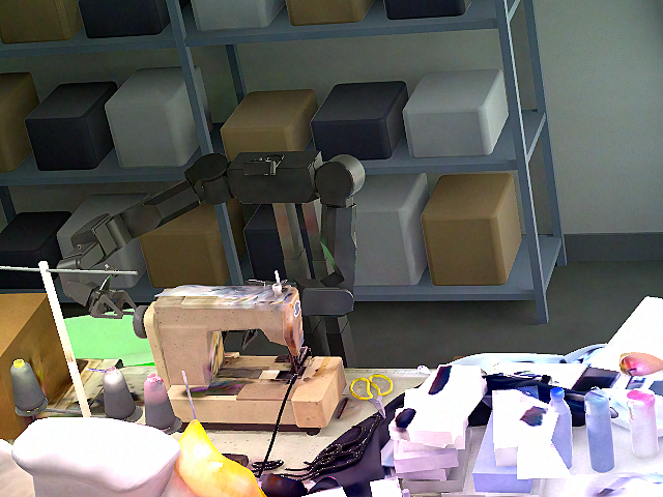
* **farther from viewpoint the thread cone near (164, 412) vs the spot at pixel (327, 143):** spot at pixel (327, 143)
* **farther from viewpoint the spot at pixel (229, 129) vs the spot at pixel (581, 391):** spot at pixel (229, 129)
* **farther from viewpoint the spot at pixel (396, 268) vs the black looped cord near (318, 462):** spot at pixel (396, 268)
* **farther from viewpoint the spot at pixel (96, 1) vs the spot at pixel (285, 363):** spot at pixel (96, 1)
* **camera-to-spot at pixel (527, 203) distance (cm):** 594
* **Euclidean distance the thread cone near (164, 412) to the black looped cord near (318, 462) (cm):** 42
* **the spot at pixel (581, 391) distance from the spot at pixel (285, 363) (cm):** 83
